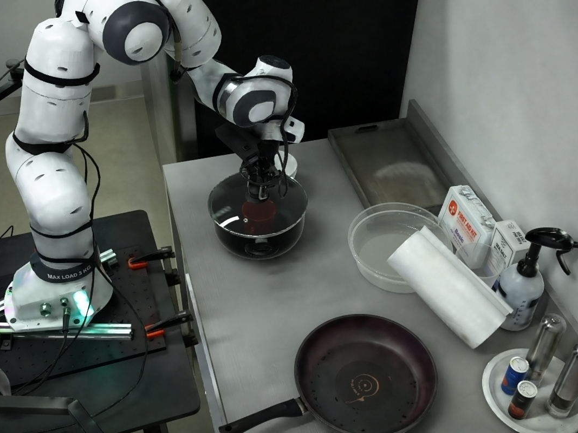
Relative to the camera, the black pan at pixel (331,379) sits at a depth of 1.57 m.
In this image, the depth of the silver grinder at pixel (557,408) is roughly 1.49 m.
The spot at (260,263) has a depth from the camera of 1.83 m.
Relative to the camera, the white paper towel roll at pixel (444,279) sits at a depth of 1.60 m.
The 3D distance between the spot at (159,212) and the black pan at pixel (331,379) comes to 1.89 m.
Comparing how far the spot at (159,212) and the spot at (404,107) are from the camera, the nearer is the spot at (404,107).
